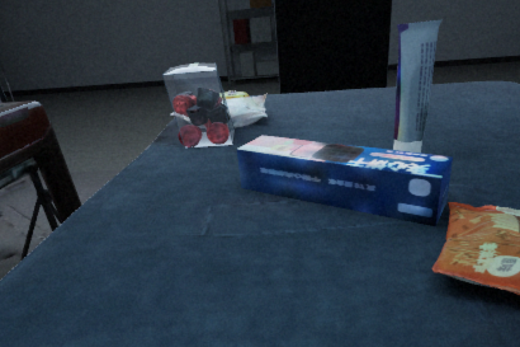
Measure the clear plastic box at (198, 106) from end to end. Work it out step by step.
Physical span ≈ 12.0 cm
Opposite edges: (188, 64), (209, 146)
Span in pixels = √((209 − 188)² + (146 − 64)²) = 85 px
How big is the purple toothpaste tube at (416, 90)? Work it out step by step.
Physical span ≈ 12.6 cm
Opposite edges: (415, 140), (419, 21)
Span in pixels = √((419 − 415)² + (140 − 21)²) = 119 px
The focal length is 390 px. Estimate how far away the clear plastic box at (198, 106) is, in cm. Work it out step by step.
Distance = focal length × physical span / span in pixels = 390 × 12.0 / 85 = 55.1 cm
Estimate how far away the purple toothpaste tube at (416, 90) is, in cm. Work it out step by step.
Distance = focal length × physical span / span in pixels = 390 × 12.6 / 119 = 41.3 cm
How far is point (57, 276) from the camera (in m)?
0.32
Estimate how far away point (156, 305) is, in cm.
27.8
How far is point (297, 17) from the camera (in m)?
1.45
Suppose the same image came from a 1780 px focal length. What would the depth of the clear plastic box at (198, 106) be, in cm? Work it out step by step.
Distance = focal length × physical span / span in pixels = 1780 × 12.0 / 85 = 251.3 cm
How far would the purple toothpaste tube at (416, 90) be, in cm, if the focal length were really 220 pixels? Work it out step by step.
Distance = focal length × physical span / span in pixels = 220 × 12.6 / 119 = 23.3 cm
